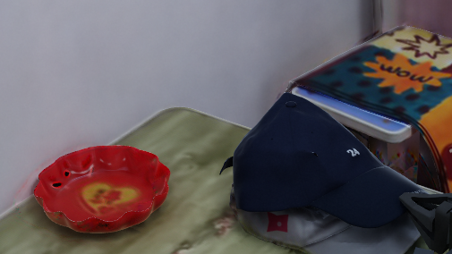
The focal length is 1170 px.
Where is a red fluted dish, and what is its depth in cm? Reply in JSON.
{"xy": [112, 197], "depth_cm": 168.6}
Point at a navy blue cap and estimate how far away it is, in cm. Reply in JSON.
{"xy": [286, 165], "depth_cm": 154.1}
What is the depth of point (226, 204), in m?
1.655
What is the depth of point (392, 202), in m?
1.489
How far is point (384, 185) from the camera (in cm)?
151.1
